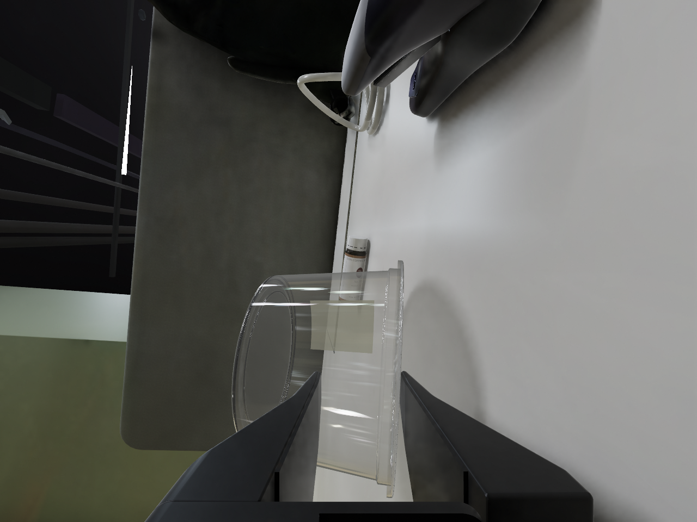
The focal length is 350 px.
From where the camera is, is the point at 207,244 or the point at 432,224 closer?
the point at 432,224

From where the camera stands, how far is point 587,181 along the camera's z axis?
0.094m

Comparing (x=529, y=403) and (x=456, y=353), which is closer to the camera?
(x=529, y=403)

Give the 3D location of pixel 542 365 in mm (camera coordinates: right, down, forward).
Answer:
(58, 31, 104)

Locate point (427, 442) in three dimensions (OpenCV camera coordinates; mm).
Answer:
(23, 52, 99)

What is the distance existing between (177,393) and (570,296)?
2.605ft

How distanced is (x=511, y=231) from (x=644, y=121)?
5.2cm

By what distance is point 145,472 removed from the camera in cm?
151.5

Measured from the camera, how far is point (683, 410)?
66 mm

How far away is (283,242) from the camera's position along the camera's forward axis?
0.731 meters

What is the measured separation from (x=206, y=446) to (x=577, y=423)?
2.675 feet

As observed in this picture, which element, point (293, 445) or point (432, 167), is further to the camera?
point (432, 167)

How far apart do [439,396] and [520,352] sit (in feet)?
0.225

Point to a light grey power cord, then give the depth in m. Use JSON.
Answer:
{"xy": [369, 103], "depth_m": 0.374}

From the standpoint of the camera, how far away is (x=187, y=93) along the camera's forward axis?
68.9 cm

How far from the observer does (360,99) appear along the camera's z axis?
575 mm

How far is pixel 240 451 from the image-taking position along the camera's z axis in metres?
0.080

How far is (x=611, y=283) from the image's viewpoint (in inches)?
3.31
